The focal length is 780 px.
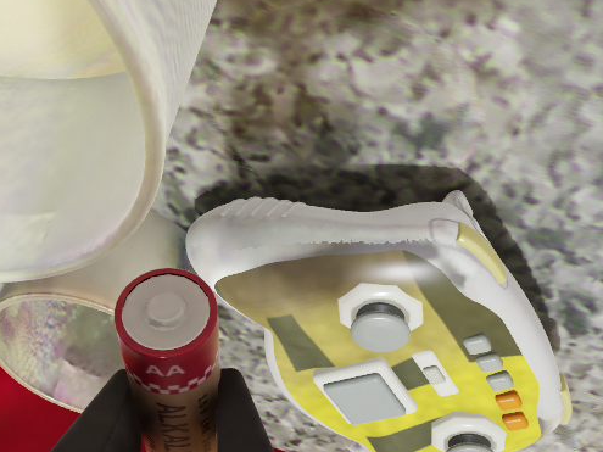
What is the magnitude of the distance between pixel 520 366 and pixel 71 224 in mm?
175

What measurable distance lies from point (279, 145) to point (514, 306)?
0.093 m

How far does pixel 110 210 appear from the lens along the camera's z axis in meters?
0.148

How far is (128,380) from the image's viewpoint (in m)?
0.118

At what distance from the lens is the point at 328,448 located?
0.414m

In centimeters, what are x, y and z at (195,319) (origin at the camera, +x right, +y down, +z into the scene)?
(-1.4, 1.3, 10.5)

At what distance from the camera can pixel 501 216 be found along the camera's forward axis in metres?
0.276

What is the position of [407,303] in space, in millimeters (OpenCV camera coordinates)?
(33, 24, 249)

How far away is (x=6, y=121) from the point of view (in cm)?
18.7

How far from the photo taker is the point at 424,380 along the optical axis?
0.924ft

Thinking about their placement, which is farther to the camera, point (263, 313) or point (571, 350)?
point (571, 350)

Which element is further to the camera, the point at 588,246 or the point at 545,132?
the point at 588,246

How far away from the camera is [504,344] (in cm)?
26.6

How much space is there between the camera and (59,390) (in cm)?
32.7

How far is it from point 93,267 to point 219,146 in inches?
2.51

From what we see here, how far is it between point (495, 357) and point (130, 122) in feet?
0.512

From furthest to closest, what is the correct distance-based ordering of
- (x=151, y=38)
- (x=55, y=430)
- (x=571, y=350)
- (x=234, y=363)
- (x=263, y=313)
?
(x=55, y=430)
(x=234, y=363)
(x=571, y=350)
(x=263, y=313)
(x=151, y=38)

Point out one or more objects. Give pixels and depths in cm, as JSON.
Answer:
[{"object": "yellow game controller", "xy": [413, 285], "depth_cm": 24.5}]
